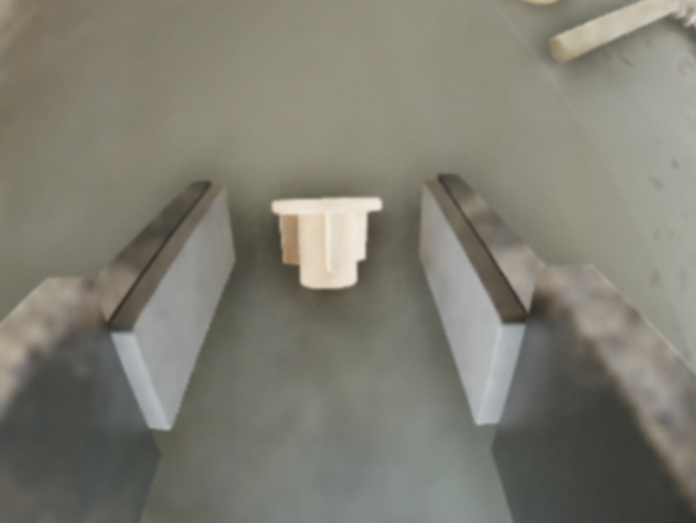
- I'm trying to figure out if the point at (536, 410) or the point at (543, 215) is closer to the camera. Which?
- the point at (536, 410)
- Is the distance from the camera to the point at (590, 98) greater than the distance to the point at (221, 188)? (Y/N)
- Y
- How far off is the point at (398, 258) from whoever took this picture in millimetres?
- around 107mm
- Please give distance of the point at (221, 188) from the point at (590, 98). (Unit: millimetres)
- around 110mm
